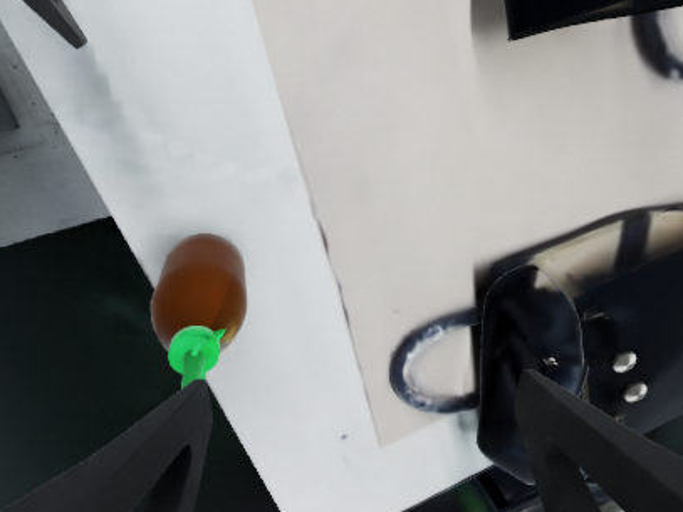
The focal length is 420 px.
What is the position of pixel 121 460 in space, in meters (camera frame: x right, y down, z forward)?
(-0.037, 0.034, 0.073)

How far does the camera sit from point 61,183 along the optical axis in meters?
0.730

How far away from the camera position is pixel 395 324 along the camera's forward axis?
0.405 m

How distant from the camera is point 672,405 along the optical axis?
478 mm

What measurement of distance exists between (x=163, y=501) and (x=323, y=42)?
0.286m

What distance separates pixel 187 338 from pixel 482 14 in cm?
31.1

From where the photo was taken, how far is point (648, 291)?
39.7 cm

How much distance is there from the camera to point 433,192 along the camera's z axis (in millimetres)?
359

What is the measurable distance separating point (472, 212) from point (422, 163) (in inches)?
2.77

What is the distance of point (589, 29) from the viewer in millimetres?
335

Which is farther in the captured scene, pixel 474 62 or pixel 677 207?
pixel 677 207

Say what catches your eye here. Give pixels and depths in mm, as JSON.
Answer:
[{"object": "brown glue bottle", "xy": [207, 279], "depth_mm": 256}, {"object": "black handbag", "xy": [648, 292], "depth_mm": 398}]

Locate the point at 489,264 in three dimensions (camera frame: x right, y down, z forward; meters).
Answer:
(0.142, 0.005, 0.404)

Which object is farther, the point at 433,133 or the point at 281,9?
the point at 433,133

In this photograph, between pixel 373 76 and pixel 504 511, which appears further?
pixel 504 511

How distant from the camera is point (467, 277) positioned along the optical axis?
0.404m

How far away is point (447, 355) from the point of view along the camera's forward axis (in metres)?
0.436

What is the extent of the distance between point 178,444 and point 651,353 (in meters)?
0.482
